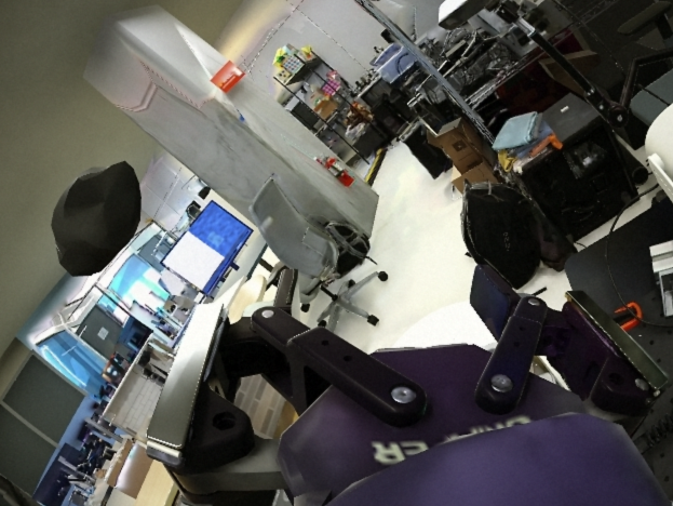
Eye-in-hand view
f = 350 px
From the camera, how far is the black backpack at x=529, y=216? A rough figure will do. Reply in plain English. The black backpack at x=529, y=216 has a depth from the camera of 46 inches.
Can you tell me which is farther away, the desk chair at x=314, y=266 or the blue folded cloth at x=543, y=132? Reply in plain English. Comparing how far the desk chair at x=314, y=266 and the blue folded cloth at x=543, y=132 are from the camera, the farther is the desk chair.
Say the depth of the surface at x=662, y=203. A rough figure will do. Reply in plain English. From where the picture was taken, the surface at x=662, y=203 is about 13 inches away.
